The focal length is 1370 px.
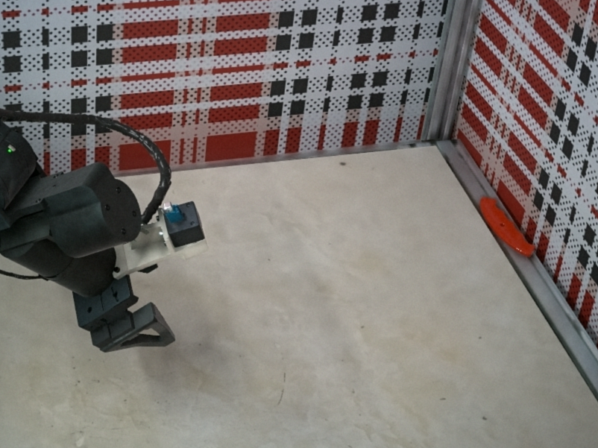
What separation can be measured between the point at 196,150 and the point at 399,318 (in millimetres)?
403

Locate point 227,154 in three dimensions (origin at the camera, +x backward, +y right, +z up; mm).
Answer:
(-1792, -95, 91)

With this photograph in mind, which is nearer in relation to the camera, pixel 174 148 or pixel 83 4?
pixel 83 4

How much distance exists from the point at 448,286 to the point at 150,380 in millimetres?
376

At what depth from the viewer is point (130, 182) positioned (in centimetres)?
166.3

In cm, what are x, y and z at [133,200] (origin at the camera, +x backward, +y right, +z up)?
(-119.7, -14.6, 2.1)

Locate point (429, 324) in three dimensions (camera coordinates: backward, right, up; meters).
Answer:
(-1.521, 0.146, -0.112)

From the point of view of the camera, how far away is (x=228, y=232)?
160.8cm

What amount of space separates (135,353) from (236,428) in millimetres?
146

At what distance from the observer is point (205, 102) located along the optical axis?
1.727 m

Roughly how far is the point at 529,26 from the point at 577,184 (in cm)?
19.8

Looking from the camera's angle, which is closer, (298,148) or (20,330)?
(20,330)

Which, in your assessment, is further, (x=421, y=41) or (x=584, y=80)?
(x=421, y=41)

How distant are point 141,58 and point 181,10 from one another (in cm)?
7.9

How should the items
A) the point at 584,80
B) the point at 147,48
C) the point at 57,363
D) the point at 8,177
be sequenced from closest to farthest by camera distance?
the point at 8,177 → the point at 57,363 → the point at 584,80 → the point at 147,48

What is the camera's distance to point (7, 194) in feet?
3.829

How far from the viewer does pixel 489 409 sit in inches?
56.27

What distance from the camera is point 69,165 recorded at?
172.4 cm

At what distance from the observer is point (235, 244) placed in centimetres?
159.2

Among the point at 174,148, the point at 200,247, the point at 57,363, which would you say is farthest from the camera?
the point at 174,148

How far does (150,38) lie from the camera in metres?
1.642

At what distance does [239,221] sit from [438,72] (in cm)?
36.1

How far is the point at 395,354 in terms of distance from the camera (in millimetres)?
1478
